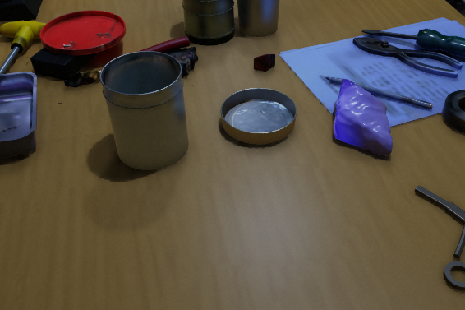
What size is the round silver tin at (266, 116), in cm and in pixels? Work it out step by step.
Actual size ~ 9.2 cm
Opposite edges: (222, 116), (295, 116)
Apparent size = 295 - 222 = 73 px
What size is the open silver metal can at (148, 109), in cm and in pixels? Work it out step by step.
Actual size ~ 13.2 cm
Opposite edges: (136, 51), (161, 168)
Apparent size = sqrt((161 - 136)**2 + (168 - 51)**2) = 120 px
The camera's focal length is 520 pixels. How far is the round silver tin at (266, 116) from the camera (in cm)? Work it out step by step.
Depth = focal length * actual size / apparent size = 520 * 9.2 / 73 = 65.5 cm
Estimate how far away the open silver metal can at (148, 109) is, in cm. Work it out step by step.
Depth = focal length * actual size / apparent size = 520 * 13.2 / 120 = 57.2 cm
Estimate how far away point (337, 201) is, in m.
0.543
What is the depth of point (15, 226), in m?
0.513
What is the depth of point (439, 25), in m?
0.841
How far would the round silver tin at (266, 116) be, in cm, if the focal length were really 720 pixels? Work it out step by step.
Depth = focal length * actual size / apparent size = 720 * 9.2 / 73 = 90.7 cm
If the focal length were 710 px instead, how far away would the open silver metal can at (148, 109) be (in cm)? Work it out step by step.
Depth = focal length * actual size / apparent size = 710 * 13.2 / 120 = 78.1 cm
